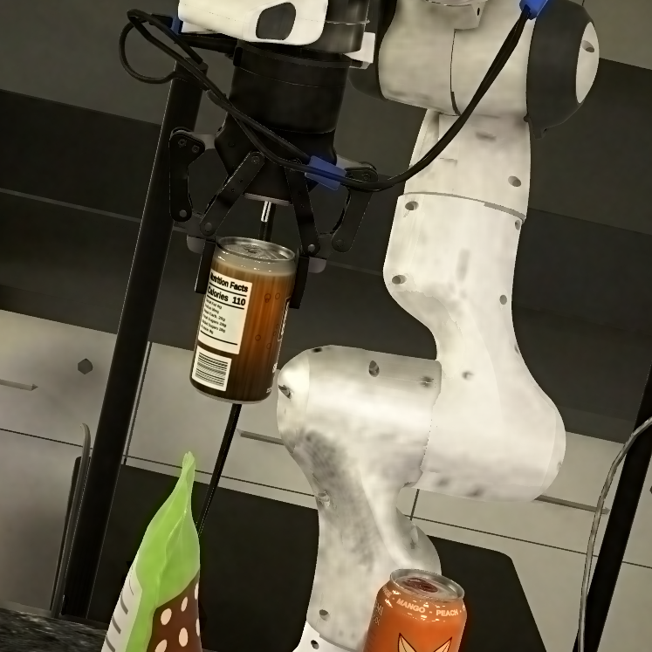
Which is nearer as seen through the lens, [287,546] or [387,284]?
[387,284]

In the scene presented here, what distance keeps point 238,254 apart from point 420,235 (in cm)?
46.7

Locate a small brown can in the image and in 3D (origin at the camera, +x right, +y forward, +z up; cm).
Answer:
(241, 277), at (-5.6, 155.6, 3.2)

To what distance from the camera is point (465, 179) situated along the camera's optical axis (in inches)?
78.63

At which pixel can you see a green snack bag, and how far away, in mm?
[162, 627], 1596 mm

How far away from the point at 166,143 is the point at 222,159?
0.67m

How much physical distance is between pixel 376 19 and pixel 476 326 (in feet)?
0.90

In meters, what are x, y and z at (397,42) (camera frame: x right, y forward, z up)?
(0.060, 1.947, 0.236)

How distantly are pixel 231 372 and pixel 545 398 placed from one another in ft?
1.70

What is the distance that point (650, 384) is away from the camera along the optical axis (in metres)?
2.37

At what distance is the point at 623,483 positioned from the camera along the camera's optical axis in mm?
2396

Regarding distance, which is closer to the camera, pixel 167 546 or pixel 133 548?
pixel 167 546

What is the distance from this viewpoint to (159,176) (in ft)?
7.32

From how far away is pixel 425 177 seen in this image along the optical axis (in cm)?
201.2

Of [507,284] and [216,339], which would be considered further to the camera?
[507,284]

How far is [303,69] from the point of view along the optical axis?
1515 millimetres

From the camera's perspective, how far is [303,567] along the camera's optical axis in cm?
278.9

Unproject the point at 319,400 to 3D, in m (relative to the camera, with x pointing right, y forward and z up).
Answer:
(-0.005, 1.967, -0.062)

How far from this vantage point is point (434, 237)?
1995 millimetres
